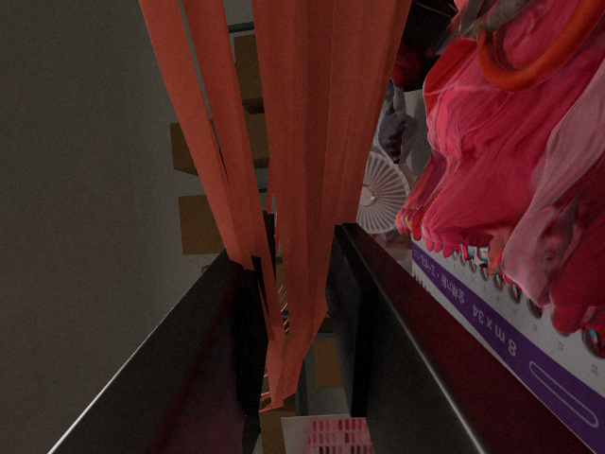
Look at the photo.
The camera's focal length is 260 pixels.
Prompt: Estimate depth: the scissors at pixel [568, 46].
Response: 11.0 cm.

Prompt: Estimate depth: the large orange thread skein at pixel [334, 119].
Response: 5.1 cm.

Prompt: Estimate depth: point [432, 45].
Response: 29.1 cm.

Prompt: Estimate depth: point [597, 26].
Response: 10.8 cm.

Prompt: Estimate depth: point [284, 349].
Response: 8.7 cm.

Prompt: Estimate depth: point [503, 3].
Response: 15.1 cm.

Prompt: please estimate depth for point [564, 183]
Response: 9.6 cm.

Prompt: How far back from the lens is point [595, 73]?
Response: 11.3 cm.

